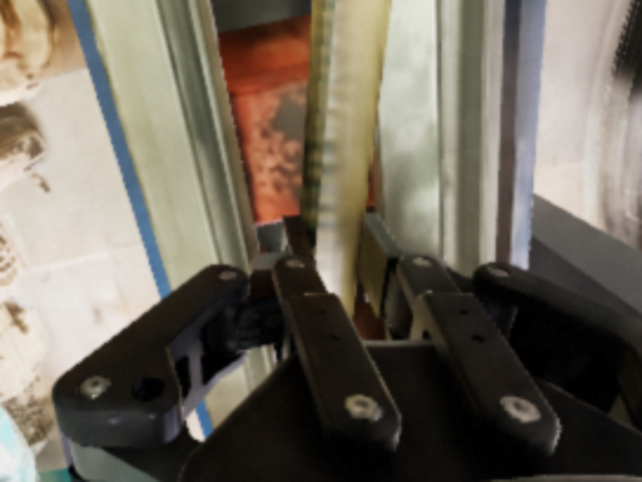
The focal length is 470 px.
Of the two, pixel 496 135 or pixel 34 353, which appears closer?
pixel 496 135

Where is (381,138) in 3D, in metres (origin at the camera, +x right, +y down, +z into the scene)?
(0.039, -0.073, 0.348)

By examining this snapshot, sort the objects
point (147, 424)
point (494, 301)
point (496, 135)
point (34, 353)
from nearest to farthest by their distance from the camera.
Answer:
1. point (147, 424)
2. point (494, 301)
3. point (496, 135)
4. point (34, 353)

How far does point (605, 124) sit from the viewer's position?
1.150 meters

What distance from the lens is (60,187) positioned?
1.078 meters

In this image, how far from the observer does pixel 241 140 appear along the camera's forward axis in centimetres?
40.1

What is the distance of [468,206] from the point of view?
371 millimetres

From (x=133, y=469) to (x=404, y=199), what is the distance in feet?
1.044

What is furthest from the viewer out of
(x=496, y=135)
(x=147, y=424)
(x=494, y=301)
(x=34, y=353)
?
(x=34, y=353)

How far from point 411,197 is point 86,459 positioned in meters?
0.321

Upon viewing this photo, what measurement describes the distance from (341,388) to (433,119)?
29.9 cm

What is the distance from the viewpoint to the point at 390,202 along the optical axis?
37.0 centimetres

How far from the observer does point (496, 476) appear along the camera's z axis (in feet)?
0.250

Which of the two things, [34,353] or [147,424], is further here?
[34,353]

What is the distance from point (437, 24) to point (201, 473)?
0.322m

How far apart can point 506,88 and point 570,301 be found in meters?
0.554

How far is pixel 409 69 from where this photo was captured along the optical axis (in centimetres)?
33.2

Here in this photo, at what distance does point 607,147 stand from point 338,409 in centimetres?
126.1

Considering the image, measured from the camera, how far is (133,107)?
30.9 cm

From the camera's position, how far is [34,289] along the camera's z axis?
1.177m

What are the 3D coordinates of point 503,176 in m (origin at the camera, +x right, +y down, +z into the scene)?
(0.228, -0.084, 0.660)

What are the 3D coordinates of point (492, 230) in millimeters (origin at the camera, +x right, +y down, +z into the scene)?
(125, -8, 386)

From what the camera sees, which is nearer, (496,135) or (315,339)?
(315,339)
